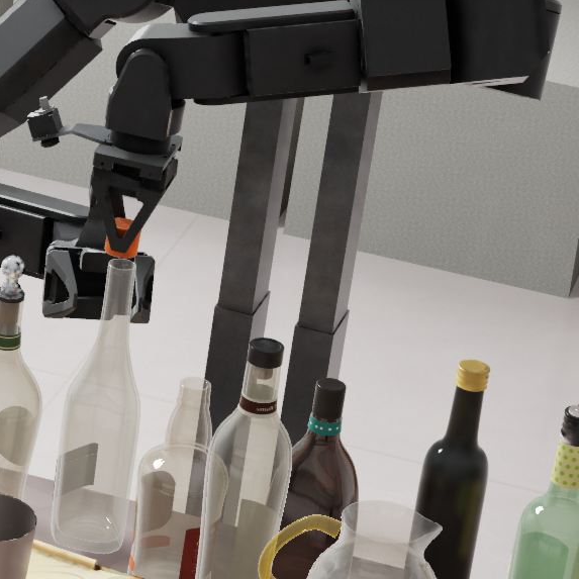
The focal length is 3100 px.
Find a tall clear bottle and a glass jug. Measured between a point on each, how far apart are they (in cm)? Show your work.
Tall clear bottle: pixel (89, 437), depth ≈ 299.1 cm
Glass jug: pixel (404, 539), depth ≈ 284.1 cm
Gap across the image ≈ 30.7 cm
Depth gap = 299.1 − 284.1 = 15.0 cm
Straight-line distance = √(gap across the image² + depth gap²) = √(30.7² + 15.0²) = 34.2 cm
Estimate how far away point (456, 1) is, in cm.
279.8
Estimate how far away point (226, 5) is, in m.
3.206
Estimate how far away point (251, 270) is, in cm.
345.6
